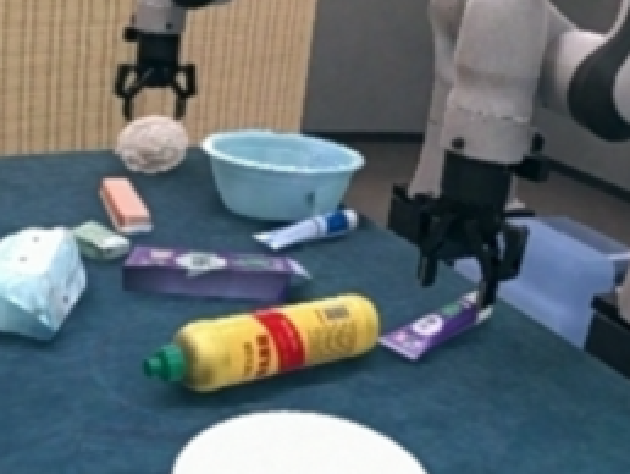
[request] Find the distance between the purple toothpaste box seen at [225, 279] and the camera.
A) 88 centimeters
B) 147 centimeters
C) 53 centimeters
D) 32 centimeters
[reply] A
[request] Of point [196, 164] and the light blue wet wipes pack seen at [45, 287], which sits deeper in the scene?
A) the light blue wet wipes pack seen at [45, 287]
B) point [196, 164]
[reply] B
[request] Please report the distance between the lens and the light blue basin seen at [250, 191].
A) 228 centimeters
B) 161 centimeters
C) 114 centimeters
[reply] C
